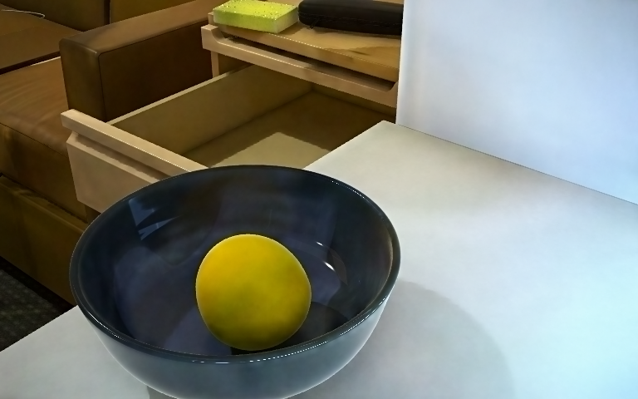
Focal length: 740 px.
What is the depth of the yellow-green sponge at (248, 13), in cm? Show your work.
True span ≈ 12.8 cm
Endpoints: (212, 9), (297, 20)
Span in pixels = sqrt((297 - 212)^2 + (20 - 9)^2) = 86 px
Distance from the camera = focal length * true span / span in pixels = 740 * 12.8 / 86 = 110.1 cm
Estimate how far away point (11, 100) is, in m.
1.52
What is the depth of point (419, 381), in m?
0.43
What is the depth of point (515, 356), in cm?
44.9
